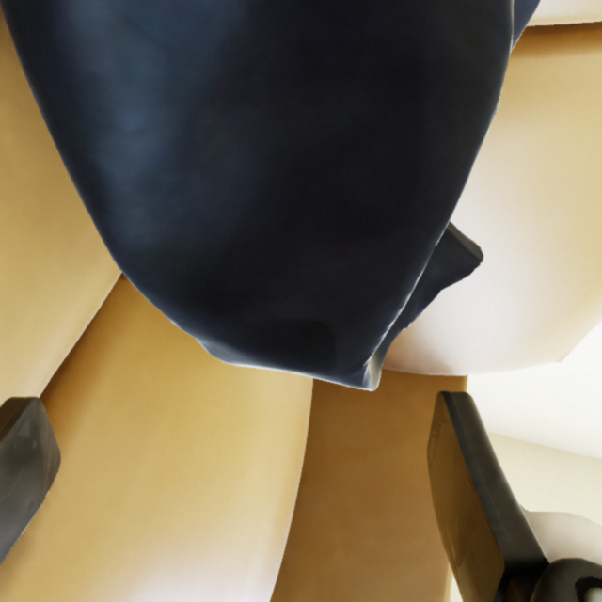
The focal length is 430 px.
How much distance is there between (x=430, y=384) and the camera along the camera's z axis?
777mm

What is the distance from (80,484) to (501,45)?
0.694ft

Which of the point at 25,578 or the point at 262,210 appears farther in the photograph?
the point at 25,578

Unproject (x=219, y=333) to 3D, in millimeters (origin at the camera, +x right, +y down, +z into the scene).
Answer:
(-22, 9, 116)

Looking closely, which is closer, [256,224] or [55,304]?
[256,224]

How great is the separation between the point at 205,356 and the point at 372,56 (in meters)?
0.191

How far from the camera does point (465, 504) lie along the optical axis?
73 millimetres

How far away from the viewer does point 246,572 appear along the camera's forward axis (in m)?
0.365

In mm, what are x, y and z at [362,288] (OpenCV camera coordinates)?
(16, -3, 111)

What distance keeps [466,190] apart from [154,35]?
37.0cm

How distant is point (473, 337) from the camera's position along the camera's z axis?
609 millimetres

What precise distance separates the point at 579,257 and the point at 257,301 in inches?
18.52

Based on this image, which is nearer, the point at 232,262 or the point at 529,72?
the point at 232,262

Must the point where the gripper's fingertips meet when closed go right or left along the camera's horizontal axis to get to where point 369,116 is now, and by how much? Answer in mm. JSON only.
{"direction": "right", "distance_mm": 29}

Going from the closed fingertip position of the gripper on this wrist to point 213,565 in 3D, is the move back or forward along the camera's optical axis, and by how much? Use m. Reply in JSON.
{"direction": "forward", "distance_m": 0.168}

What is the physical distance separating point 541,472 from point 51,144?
4.999 feet

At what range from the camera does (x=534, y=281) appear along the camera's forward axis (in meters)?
0.496

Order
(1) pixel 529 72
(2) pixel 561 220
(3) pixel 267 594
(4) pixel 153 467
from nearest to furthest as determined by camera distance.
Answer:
(4) pixel 153 467, (1) pixel 529 72, (2) pixel 561 220, (3) pixel 267 594

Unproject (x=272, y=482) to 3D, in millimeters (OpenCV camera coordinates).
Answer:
(-27, 173, 412)

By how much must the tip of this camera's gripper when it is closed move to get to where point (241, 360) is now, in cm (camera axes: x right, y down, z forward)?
(-0.5, -0.3, 1.9)

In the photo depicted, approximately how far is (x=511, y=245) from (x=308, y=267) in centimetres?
40.9

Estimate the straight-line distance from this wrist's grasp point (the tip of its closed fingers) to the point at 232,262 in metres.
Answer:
0.031

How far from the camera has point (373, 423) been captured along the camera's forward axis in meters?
0.745

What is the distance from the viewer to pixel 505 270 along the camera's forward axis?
0.484m

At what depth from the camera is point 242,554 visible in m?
0.339

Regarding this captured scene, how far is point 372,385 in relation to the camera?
0.137 metres

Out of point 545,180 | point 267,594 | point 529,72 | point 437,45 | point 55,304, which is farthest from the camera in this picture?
point 267,594
